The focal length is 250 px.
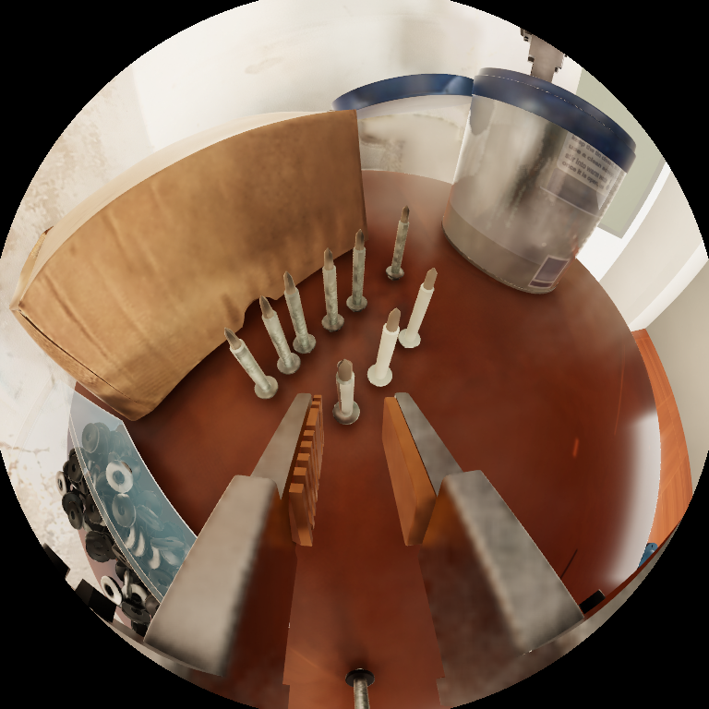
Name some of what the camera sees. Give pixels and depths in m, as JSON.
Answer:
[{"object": "white fastener", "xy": [421, 305], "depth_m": 0.112}, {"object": "brown cardboard box", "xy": [90, 288], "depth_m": 0.063}]

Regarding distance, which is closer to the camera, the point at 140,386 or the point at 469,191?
the point at 140,386

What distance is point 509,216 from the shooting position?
0.133 m

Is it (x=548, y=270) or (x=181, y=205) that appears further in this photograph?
(x=548, y=270)

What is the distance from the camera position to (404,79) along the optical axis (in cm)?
9.6

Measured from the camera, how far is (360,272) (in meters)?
0.128

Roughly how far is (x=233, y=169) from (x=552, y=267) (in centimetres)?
21.9

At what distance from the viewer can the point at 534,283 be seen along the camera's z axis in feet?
0.537

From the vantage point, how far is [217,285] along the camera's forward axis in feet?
0.387

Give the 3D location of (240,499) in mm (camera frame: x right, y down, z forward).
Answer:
(-14, 18, 26)

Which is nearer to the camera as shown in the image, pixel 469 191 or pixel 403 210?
pixel 403 210

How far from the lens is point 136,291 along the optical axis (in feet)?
0.270

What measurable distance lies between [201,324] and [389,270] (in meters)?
0.124

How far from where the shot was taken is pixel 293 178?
112 millimetres

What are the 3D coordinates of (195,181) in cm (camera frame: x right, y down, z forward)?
(-7.0, -7.6, 7.7)

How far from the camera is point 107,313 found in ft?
0.245

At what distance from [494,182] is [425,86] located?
0.285ft

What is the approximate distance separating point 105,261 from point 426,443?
0.440 ft
